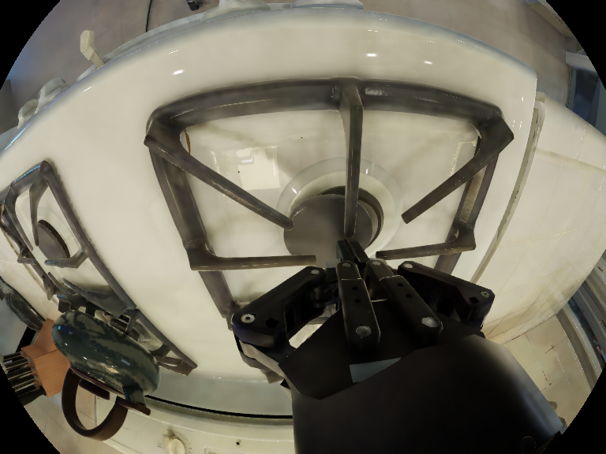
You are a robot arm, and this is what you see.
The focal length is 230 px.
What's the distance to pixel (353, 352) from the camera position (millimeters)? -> 68 mm
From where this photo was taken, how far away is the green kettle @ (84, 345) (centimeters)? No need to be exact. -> 18 cm
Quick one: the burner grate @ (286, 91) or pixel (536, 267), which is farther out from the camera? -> pixel (536, 267)
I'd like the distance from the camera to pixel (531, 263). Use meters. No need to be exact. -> 0.22 m
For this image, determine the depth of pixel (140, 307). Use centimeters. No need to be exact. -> 25 cm
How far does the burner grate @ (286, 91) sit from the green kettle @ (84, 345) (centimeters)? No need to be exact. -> 38 cm
